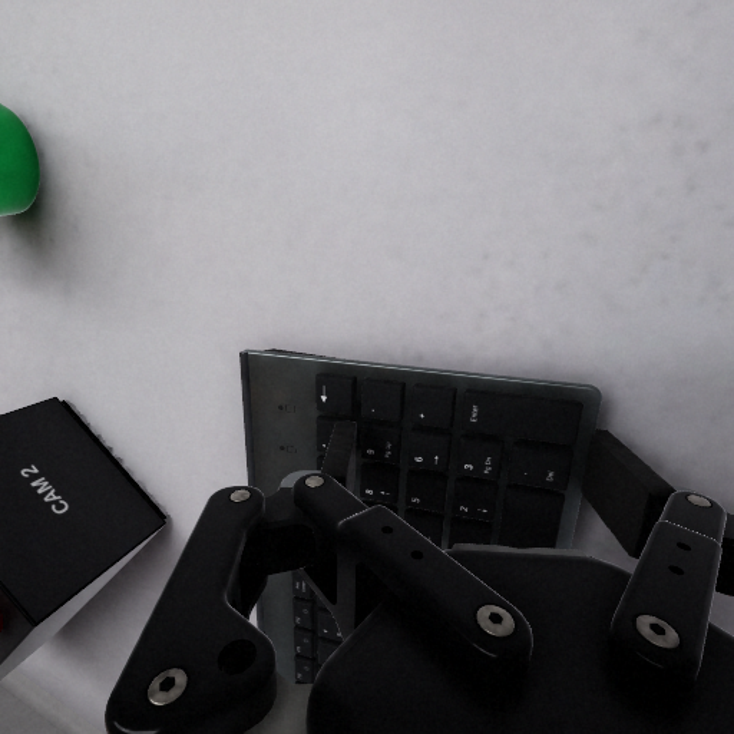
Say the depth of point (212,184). 18.0 cm
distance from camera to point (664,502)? 11.6 cm
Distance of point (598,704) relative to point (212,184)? 20.2 cm
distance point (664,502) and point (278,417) 13.7 cm
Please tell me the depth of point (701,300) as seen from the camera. 13.3 cm
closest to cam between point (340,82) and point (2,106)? point (340,82)
